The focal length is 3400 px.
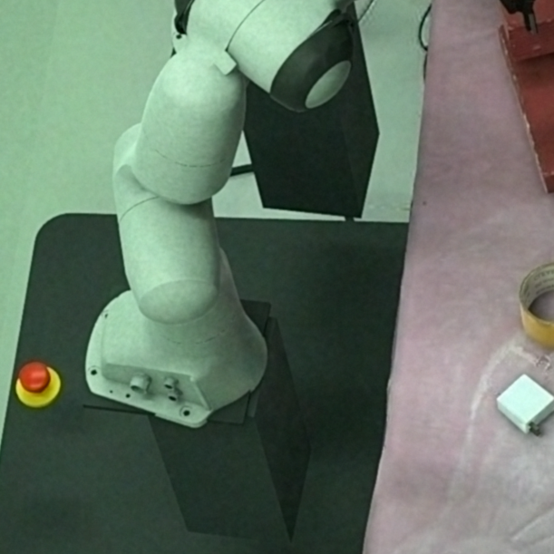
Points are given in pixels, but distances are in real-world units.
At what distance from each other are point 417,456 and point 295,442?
35.2cm

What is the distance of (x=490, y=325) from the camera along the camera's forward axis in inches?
164.01

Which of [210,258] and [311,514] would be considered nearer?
[210,258]

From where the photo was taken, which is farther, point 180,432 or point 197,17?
point 180,432

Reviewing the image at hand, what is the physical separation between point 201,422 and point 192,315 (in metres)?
0.33

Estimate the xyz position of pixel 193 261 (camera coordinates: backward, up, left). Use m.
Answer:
(-3.824, 0.017, 0.094)

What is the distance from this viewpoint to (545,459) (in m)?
4.07

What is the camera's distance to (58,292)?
4927 millimetres

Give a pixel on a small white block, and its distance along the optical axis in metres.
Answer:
(534, 399), 4.077 metres

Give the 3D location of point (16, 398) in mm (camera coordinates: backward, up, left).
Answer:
(-4848, -173, 370)

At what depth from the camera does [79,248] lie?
16.272 ft

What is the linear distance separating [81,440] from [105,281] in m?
0.26

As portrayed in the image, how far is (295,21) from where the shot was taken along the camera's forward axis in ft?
11.90

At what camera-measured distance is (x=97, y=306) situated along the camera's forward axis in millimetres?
4907

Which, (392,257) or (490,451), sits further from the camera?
(392,257)

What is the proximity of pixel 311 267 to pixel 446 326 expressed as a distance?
2.431 feet

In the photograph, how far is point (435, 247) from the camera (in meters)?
4.23

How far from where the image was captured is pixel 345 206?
4.67 metres
